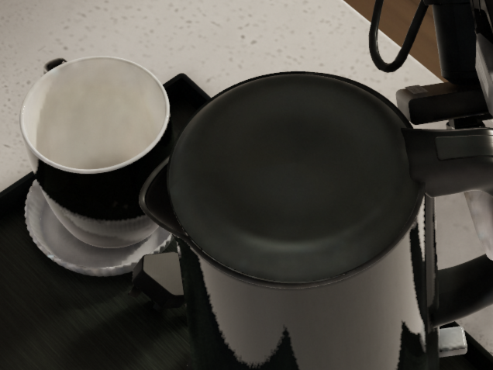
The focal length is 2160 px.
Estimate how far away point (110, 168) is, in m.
1.29
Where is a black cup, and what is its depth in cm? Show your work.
Pixel: (106, 122)
Edge pixels: (96, 55), (96, 246)
Size in pixels = 246 - 55 = 191 px
Physical size ~ 11.9 cm
Distance = focal length * physical size / size in pixels = 2160 * 11.9 / 191 = 134.6 cm
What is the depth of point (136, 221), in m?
1.35
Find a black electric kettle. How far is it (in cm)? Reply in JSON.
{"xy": [285, 337], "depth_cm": 112.5}
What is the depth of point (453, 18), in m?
1.15
